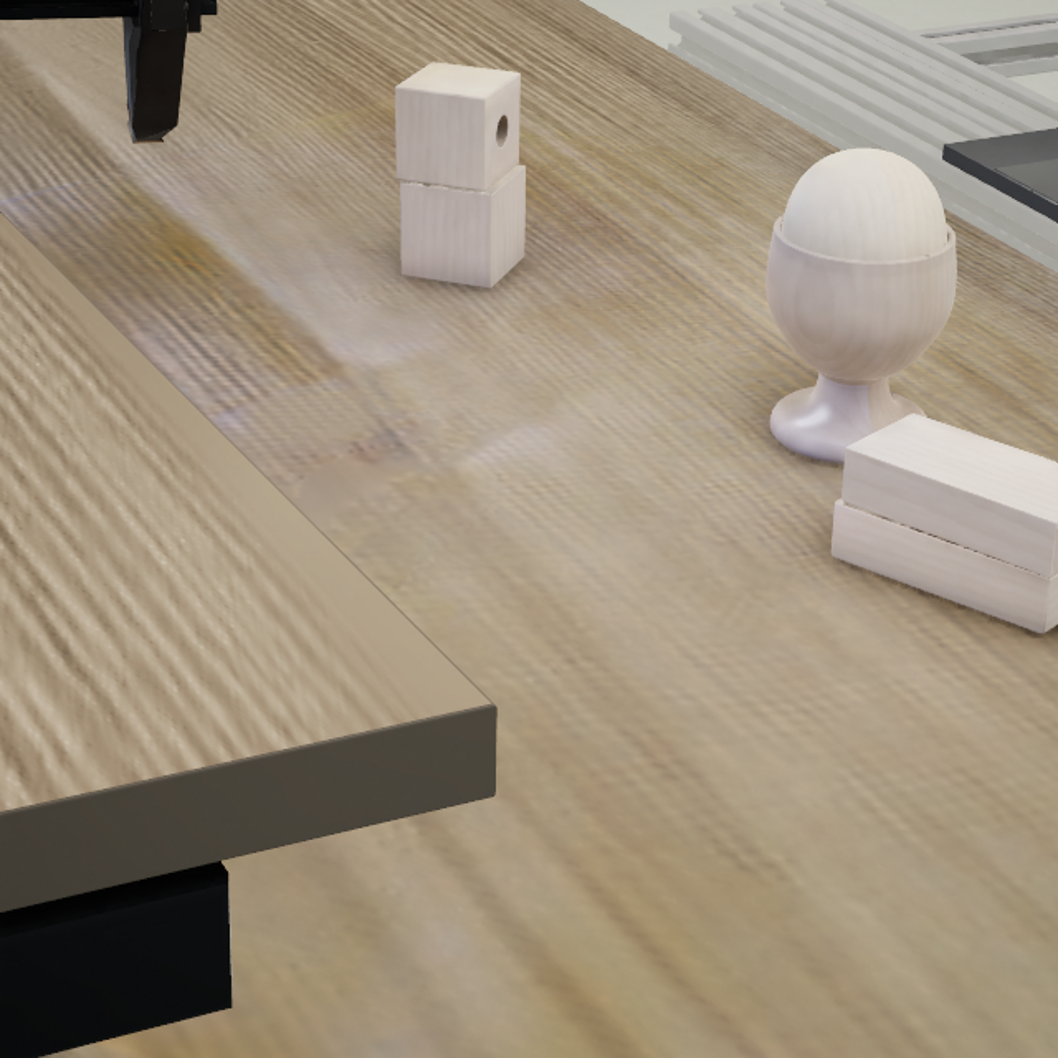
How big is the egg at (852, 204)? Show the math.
Actual span ≈ 4.0 cm
Edges: (786, 204), (941, 204)
Span in the image = 941 − 786 = 155 px
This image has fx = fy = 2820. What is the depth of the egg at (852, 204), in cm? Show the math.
Distance = focal length × actual span ÷ span in the image = 2820 × 4.0 ÷ 155 = 72.8 cm
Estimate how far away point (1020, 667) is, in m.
0.646
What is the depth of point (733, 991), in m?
0.531
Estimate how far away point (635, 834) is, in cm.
57.9
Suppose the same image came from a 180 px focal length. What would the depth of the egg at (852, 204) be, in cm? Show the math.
Distance = focal length × actual span ÷ span in the image = 180 × 4.0 ÷ 155 = 4.6 cm
